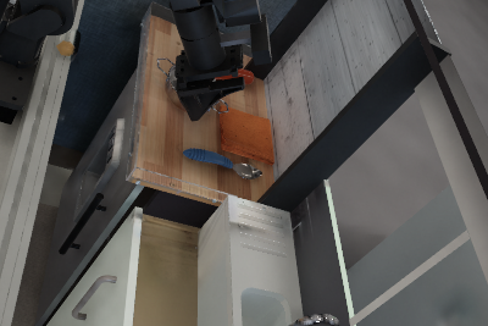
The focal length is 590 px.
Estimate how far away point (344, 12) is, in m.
0.990
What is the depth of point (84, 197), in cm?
106.8
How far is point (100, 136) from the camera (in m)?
1.165
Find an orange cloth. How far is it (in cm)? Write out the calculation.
Location: (249, 139)
Opposite edges: (220, 127), (271, 142)
Size in pixels = sqrt((271 - 220)^2 + (142 - 127)^2) = 53 px
Physical size ≈ 9.6 cm
Depth = focal length * physical size / size in pixels = 590 * 9.6 / 53 = 106.9 cm
